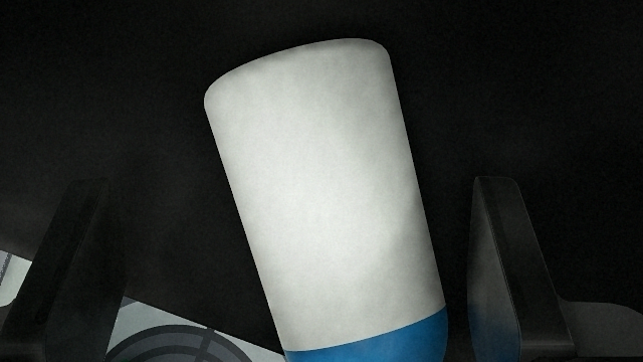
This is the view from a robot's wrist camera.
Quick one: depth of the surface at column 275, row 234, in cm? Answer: About 11.4 centimetres.
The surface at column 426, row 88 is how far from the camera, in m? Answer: I'd estimate 0.143 metres.
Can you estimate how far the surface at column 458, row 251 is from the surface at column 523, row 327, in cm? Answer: Around 5.2 centimetres.
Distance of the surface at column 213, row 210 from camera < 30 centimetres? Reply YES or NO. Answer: YES
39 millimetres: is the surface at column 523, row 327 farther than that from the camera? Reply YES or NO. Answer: YES
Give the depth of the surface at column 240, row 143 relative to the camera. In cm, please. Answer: Estimated at 11.5 centimetres.
